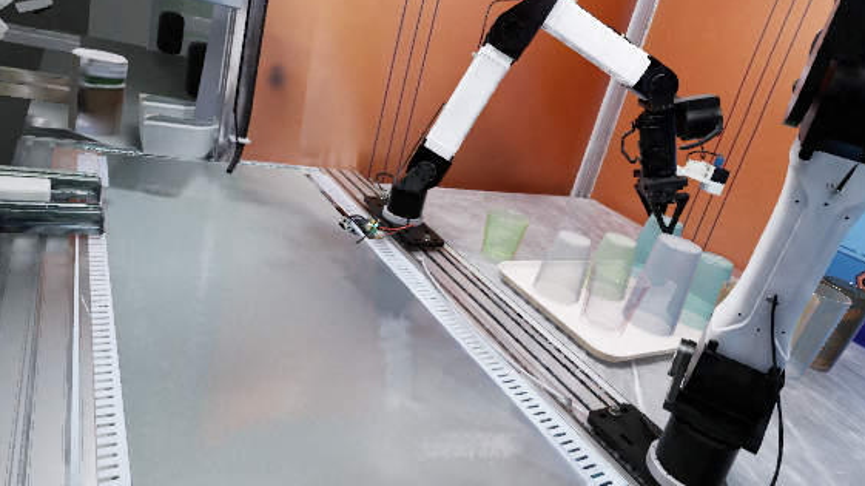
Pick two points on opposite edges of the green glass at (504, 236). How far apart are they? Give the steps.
Real size ≈ 6.4 cm
Endpoints: (484, 231), (520, 240)
Size in pixels = sqrt((520 - 484)^2 + (240 - 231)^2) = 37 px
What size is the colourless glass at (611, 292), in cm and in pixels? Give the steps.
Real size ≈ 11.4 cm
Endpoints: (592, 332), (625, 265)
Size in pixels = sqrt((625 - 592)^2 + (332 - 265)^2) = 75 px
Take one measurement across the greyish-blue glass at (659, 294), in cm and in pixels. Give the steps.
Real size ≈ 15.1 cm
Endpoints: (647, 332), (680, 237)
Size in pixels = sqrt((680 - 647)^2 + (332 - 237)^2) = 101 px
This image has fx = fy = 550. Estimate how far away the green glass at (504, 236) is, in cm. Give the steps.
Depth = focal length * real size / size in pixels = 550 * 6.4 / 37 = 95.1 cm
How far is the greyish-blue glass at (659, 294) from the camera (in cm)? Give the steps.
Depth = focal length * real size / size in pixels = 550 * 15.1 / 101 = 82.2 cm
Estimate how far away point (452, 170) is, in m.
1.40
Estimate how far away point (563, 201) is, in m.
1.50
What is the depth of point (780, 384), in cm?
46.2
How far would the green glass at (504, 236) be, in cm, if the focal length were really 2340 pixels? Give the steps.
Depth = focal length * real size / size in pixels = 2340 * 6.4 / 37 = 404.8 cm
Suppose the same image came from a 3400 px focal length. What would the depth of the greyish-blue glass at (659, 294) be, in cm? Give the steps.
Depth = focal length * real size / size in pixels = 3400 * 15.1 / 101 = 508.3 cm
